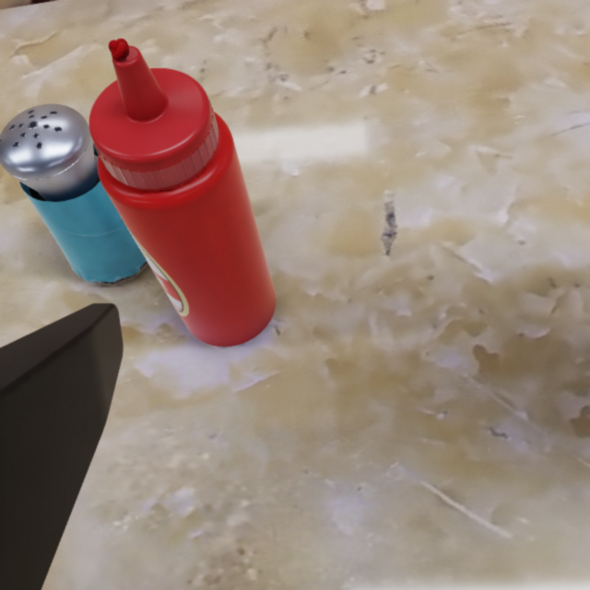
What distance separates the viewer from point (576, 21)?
1.226ft

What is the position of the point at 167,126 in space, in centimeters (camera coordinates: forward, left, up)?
(18.5, 3.8, 5.0)

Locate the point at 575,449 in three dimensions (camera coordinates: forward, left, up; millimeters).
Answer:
(257, -116, -64)

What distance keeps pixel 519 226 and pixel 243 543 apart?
0.198 meters

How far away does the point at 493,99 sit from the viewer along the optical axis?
351 millimetres

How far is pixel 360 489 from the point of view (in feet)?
0.846

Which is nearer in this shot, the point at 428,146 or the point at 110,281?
the point at 110,281

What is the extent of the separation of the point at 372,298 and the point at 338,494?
0.093 meters

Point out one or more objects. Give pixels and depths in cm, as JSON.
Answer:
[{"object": "red ketchup squeeze bottle", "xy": [206, 224], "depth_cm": 21.1}]

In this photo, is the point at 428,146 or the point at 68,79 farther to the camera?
the point at 68,79

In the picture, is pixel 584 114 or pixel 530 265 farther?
pixel 584 114

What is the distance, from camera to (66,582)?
253 mm

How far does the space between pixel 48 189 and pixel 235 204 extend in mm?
90

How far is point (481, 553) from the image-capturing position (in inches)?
9.52

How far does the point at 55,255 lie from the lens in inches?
13.05

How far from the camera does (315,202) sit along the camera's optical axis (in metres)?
0.330

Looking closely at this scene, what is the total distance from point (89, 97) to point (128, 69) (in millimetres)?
239

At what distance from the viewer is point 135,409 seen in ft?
0.935
